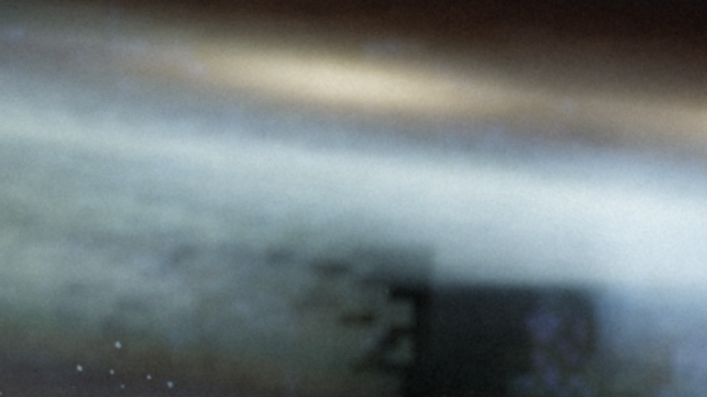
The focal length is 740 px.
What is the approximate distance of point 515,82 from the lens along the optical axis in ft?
0.266

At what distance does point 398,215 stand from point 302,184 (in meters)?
0.012

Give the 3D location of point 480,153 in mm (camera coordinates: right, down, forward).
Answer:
(14, -5, 82)

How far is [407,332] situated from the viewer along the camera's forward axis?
3.56 inches

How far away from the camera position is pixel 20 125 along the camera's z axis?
0.089m

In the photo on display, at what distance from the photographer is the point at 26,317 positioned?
100 millimetres

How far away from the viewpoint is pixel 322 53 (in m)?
0.084

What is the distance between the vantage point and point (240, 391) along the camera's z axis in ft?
0.330

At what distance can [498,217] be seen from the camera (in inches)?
3.25

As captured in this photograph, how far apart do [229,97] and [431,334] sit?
37 millimetres

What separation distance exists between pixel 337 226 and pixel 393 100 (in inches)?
0.63

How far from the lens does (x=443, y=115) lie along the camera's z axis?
8.2 cm

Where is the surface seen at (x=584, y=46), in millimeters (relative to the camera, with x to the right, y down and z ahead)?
(26, -17, 81)

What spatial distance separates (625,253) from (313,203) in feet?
0.117

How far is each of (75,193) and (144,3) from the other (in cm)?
2.4

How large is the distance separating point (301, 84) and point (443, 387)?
4.2cm

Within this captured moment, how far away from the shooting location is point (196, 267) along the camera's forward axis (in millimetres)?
91

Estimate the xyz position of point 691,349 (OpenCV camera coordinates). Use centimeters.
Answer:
(3.9, 1.7, 8.5)
